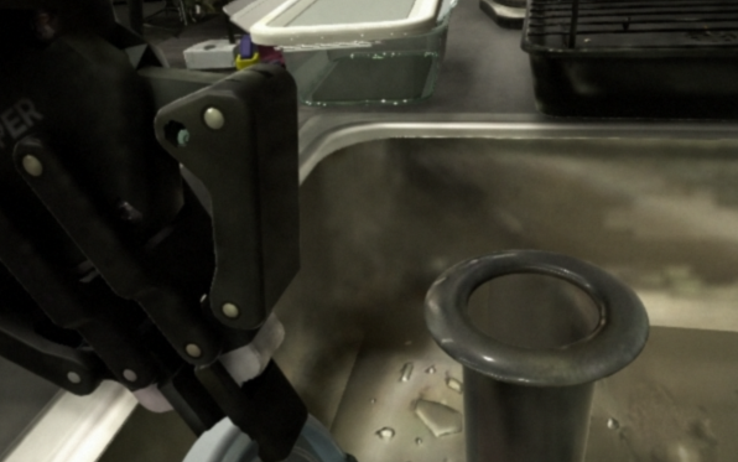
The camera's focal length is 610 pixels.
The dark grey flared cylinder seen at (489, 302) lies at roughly twenty-six centimetres from the camera.
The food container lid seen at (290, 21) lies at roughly forty-five centimetres from the camera.
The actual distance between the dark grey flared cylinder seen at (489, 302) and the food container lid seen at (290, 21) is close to twenty-nine centimetres.
